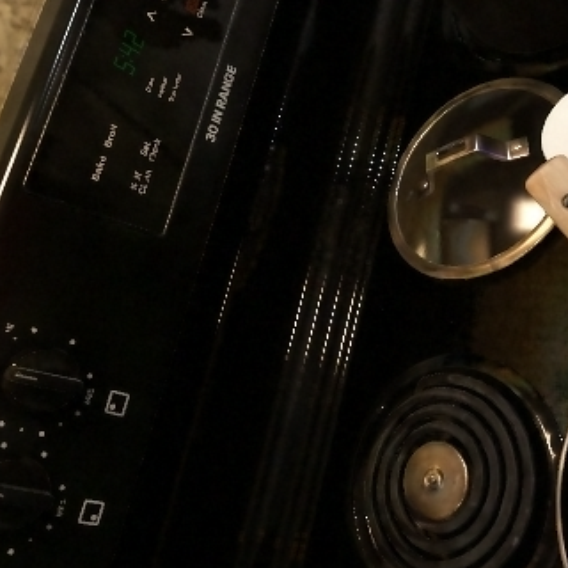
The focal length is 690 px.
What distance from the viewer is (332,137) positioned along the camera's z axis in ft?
2.156

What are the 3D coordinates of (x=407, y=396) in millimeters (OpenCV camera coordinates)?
(97, 89, 534)

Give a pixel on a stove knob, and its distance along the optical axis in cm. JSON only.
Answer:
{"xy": [23, 384], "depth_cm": 44.7}

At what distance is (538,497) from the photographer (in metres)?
0.456

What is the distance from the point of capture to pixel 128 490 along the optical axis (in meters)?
0.477

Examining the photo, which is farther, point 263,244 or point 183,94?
point 263,244

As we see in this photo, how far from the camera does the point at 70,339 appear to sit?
1.553ft

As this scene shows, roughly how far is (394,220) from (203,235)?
0.555ft

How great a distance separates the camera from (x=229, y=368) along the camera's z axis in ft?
1.897

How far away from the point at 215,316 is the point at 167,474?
13.1 centimetres

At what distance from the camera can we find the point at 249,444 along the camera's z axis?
0.588m

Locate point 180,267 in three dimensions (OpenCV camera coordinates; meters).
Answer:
(-0.075, -0.012, 0.511)

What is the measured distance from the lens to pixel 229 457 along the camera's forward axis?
57.5 cm

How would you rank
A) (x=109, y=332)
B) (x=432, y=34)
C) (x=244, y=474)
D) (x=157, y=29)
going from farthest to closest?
1. (x=432, y=34)
2. (x=244, y=474)
3. (x=157, y=29)
4. (x=109, y=332)

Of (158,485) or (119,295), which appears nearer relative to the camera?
(119,295)

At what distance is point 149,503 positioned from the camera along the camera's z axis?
0.556 meters

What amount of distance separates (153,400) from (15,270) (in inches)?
4.96

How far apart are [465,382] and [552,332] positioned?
0.069 metres
